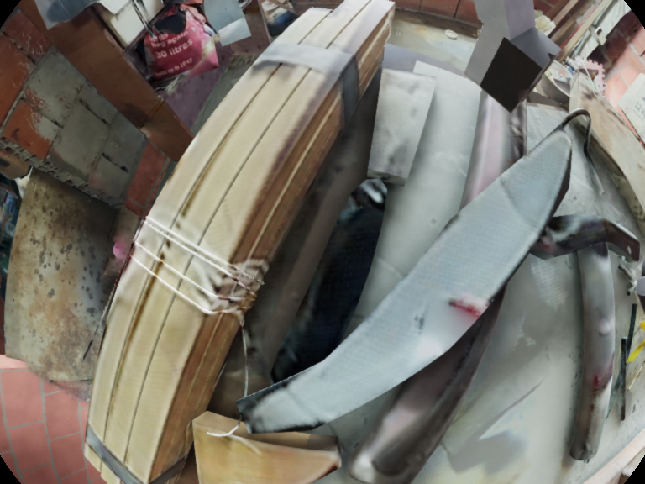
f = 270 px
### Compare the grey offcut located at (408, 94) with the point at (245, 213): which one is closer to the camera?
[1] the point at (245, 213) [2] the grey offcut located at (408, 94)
1

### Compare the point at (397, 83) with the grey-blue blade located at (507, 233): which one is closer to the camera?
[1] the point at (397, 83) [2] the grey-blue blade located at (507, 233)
2

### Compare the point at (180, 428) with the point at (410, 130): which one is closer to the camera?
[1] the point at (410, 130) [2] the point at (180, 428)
2

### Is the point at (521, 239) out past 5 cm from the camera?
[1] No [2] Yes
2

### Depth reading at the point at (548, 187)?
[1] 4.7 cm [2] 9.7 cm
2

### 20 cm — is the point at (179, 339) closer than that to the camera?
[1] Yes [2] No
1

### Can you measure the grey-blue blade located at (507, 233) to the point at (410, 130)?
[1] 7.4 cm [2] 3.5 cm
1

